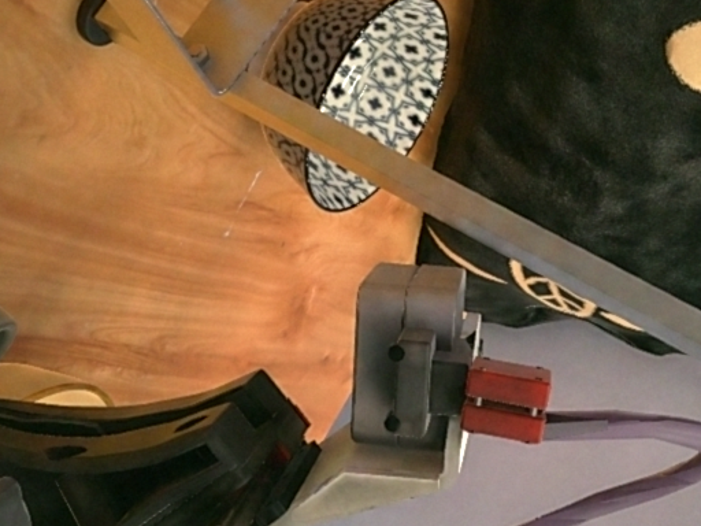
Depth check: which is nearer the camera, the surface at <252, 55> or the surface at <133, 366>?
The surface at <252, 55>.
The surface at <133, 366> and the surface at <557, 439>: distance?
0.400m.
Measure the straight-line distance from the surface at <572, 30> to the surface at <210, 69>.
0.272m.
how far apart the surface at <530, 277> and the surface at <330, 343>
0.147m.
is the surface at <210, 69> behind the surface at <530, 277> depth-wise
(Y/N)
N.
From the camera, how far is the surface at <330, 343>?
0.834m.
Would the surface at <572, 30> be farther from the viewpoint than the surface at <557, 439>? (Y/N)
Y.
